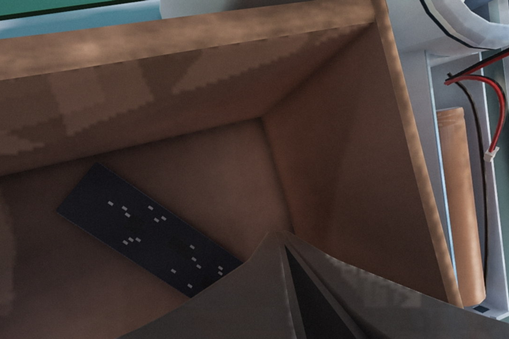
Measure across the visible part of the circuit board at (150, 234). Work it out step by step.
Physical size ≈ 2.0 cm
Edges: (132, 261), (168, 210)
Apparent size = √((168 - 132)² + (261 - 210)²) = 62 px
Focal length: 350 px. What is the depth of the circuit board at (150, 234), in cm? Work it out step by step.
Depth = focal length · physical size / apparent size = 350 · 2.0 / 62 = 11.3 cm
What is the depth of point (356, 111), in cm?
7.9
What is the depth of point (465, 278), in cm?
12.6
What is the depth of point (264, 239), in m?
0.077
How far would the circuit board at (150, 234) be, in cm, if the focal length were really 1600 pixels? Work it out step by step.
Depth = focal length · physical size / apparent size = 1600 · 2.0 / 62 = 51.6 cm
